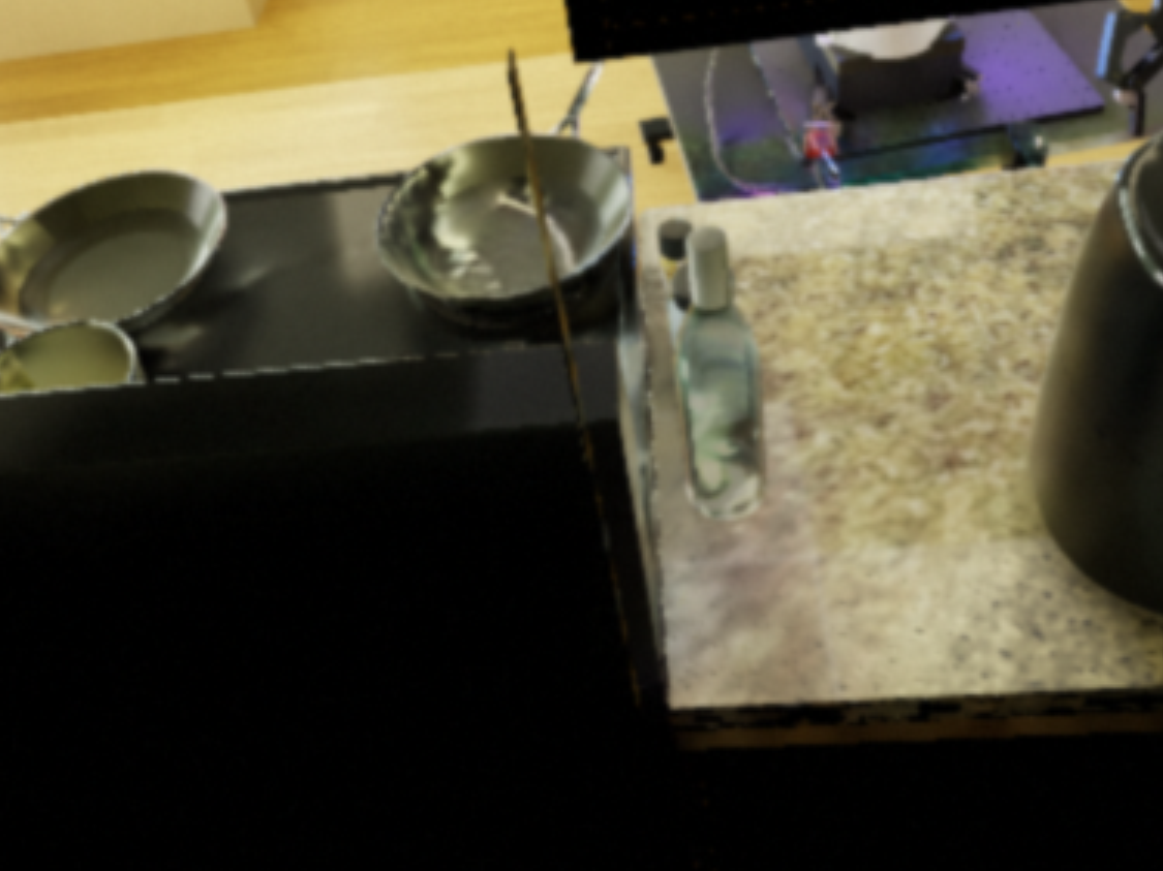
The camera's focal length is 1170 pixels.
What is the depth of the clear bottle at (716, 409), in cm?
91.6
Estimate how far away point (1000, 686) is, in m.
0.864
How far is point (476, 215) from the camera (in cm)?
127.6
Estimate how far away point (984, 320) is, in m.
1.131
